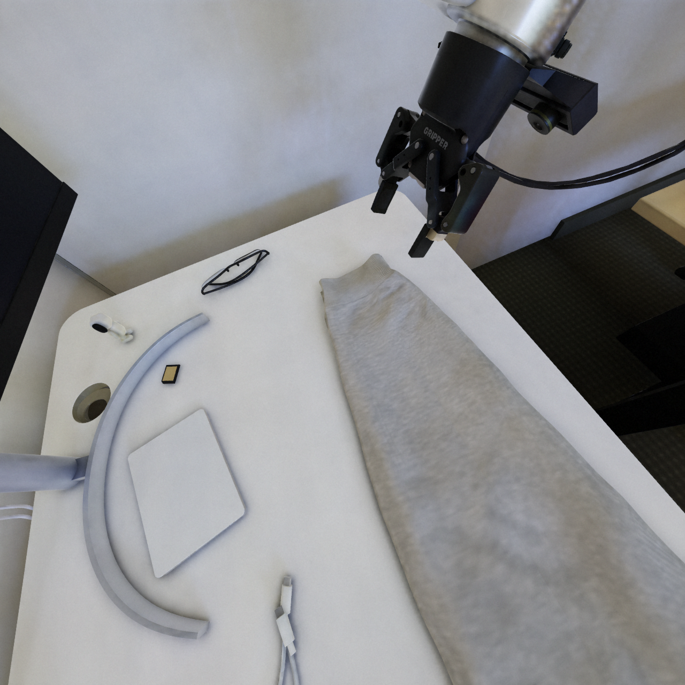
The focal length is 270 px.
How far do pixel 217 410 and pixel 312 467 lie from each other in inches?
6.56

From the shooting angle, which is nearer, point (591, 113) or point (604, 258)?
point (591, 113)

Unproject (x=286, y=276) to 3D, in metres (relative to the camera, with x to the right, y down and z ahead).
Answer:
(-0.104, -0.121, 0.497)

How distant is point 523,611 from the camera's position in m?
0.24

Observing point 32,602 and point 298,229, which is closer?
point 32,602

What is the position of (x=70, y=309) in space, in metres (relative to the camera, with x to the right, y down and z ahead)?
(-0.606, -0.073, 0.598)

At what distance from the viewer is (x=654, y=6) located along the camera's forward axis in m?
0.66

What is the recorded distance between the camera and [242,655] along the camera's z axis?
27.4cm

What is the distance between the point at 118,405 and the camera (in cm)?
41.0

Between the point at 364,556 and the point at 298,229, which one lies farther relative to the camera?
the point at 298,229

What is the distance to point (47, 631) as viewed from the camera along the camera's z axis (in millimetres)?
306

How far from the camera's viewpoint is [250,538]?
0.32m

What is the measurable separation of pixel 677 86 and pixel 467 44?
1.40 meters

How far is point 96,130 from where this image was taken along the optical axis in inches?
18.68

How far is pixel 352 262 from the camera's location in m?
0.49

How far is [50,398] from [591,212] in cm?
202.8

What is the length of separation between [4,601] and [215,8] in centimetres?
87.2
